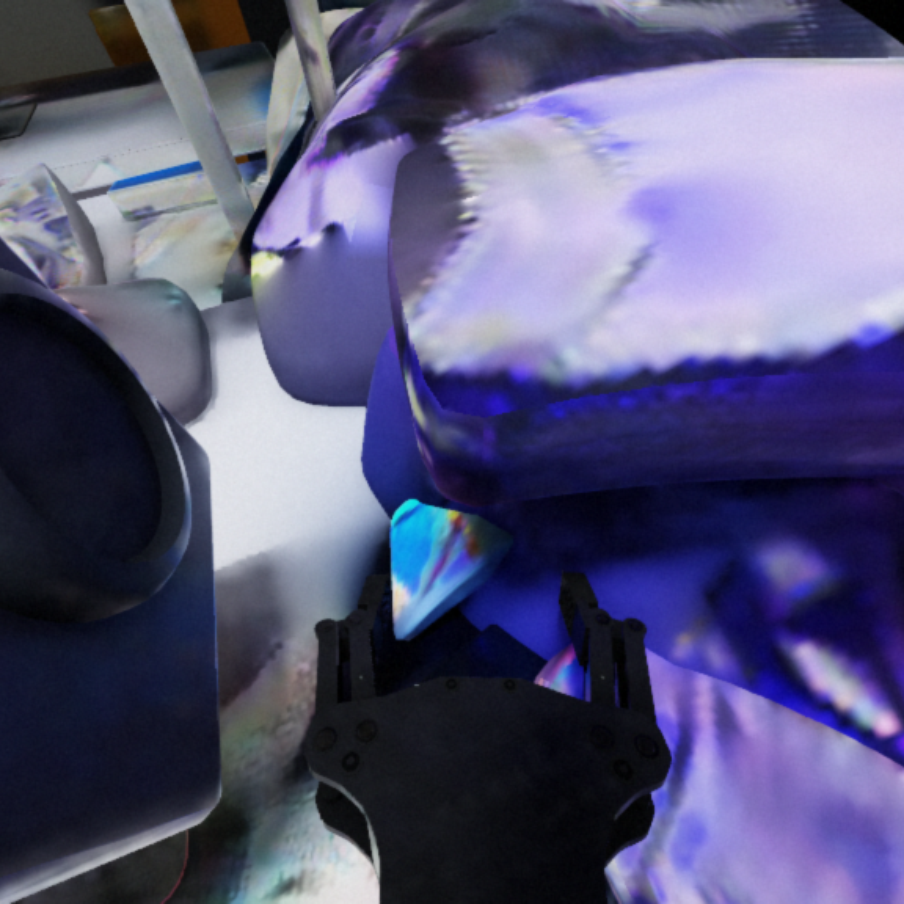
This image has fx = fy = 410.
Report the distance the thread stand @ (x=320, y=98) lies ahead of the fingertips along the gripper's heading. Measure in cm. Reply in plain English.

Depth-wise, along the approach, the thread stand @ (x=320, y=98) lies in front of the fingers by 20.7 centimeters.

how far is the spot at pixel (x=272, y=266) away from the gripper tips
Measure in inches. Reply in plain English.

The gap between the jaw tips and the spot at pixel (x=272, y=266) is about 9.9 inches.

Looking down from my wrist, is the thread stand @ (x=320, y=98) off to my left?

yes

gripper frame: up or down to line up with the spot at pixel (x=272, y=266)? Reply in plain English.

In the tool frame, the vertical direction toward the spot at pixel (x=272, y=266) is up.

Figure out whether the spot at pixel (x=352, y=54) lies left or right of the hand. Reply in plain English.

The spot at pixel (x=352, y=54) is positioned to the gripper's left.

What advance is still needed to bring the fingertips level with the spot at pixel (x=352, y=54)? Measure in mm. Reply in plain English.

The along-axis distance from the fingertips to the spot at pixel (x=352, y=54) works out to 274 millimeters.

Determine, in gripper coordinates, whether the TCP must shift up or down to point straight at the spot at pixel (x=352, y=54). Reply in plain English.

For pointing at the spot at pixel (x=352, y=54), the required vertical shift in the end effector's frame is up.

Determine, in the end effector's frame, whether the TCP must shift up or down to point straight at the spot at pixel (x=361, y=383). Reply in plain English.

For pointing at the spot at pixel (x=361, y=383), the required vertical shift in the gripper's frame is up.

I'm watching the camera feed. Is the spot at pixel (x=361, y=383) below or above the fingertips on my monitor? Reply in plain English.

In the image, the spot at pixel (x=361, y=383) is above the fingertips.

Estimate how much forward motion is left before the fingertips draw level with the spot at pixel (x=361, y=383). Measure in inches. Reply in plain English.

The spot at pixel (x=361, y=383) lies ahead of the gripper tips, along the gripper axis, by 5.5 inches.

